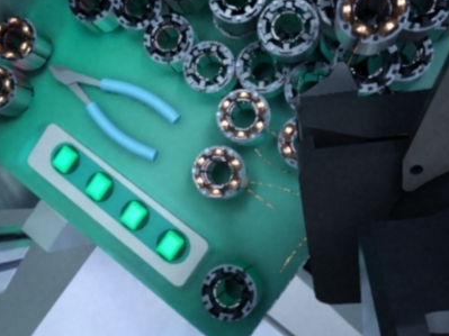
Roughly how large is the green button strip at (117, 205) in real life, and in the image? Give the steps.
True size ≈ 16.0 cm
Opposite edges: (37, 143), (196, 266)
Apparent size = √((196 - 37)² + (266 - 143)²) = 201 px
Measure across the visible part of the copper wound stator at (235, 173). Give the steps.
True size ≈ 3.0 cm
Opposite edges: (231, 197), (239, 154)
Apparent size = √((239 - 231)² + (197 - 154)²) = 44 px
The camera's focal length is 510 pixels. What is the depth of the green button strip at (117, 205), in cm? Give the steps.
Distance = focal length · true size / apparent size = 510 · 16.0 / 201 = 40.6 cm
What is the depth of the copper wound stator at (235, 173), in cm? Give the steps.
Distance = focal length · true size / apparent size = 510 · 3.0 / 44 = 34.8 cm
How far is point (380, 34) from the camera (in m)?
0.271
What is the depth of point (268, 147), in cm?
37.6
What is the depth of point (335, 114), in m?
0.158
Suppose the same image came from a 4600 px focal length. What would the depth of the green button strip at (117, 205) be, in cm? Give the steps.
Distance = focal length · true size / apparent size = 4600 · 16.0 / 201 = 366.2 cm
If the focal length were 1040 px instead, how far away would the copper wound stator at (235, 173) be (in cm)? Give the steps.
Distance = focal length · true size / apparent size = 1040 · 3.0 / 44 = 70.9 cm
